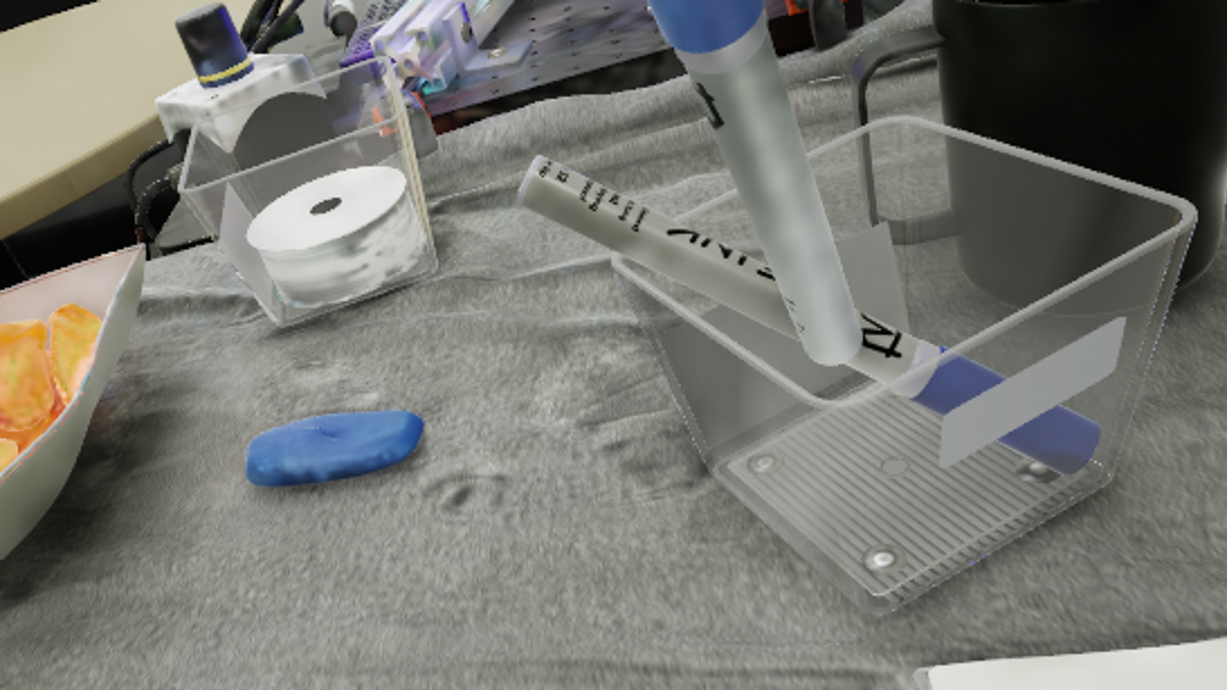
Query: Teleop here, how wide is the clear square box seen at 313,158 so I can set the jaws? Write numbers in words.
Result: nine centimetres
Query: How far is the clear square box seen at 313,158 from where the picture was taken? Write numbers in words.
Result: forty-four centimetres
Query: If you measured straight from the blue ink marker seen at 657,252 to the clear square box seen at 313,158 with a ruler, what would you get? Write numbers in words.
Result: twenty-one centimetres
